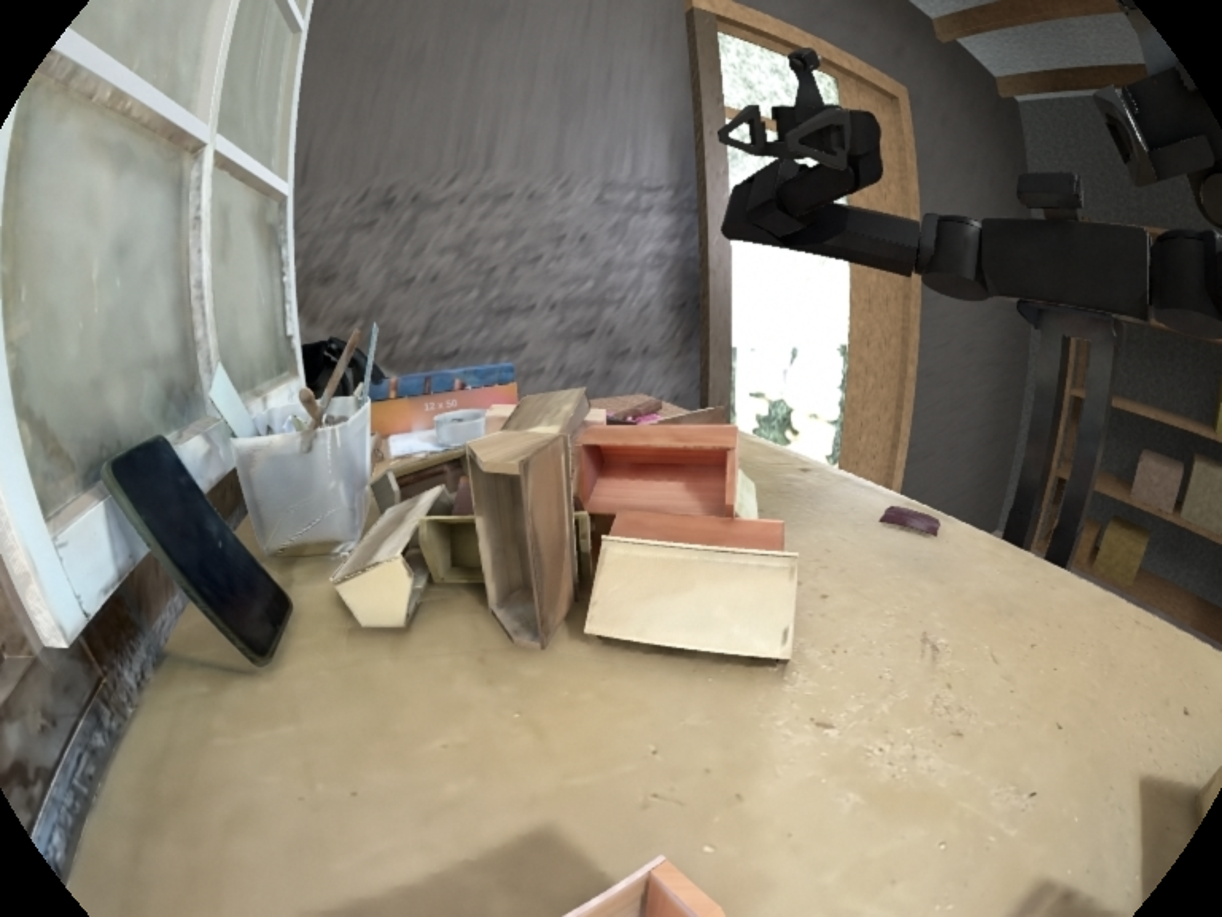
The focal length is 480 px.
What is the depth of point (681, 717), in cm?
22.3
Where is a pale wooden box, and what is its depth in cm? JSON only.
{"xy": [677, 604], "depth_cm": 26.8}
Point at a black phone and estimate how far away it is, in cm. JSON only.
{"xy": [196, 558], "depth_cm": 21.8}
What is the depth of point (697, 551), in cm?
28.0
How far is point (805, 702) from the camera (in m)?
0.22
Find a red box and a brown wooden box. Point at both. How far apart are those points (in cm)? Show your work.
Red box: pixel (659, 452), depth ~ 39.5 cm
Brown wooden box: pixel (529, 518), depth ~ 24.7 cm
Offset in the image plane ~ 9.1 cm
Depth offset = 39.5 - 24.7 = 14.8 cm
Total distance = sqrt(offset in the image plane**2 + depth offset**2) = sqrt(9.1**2 + 14.8**2) = 17.4 cm
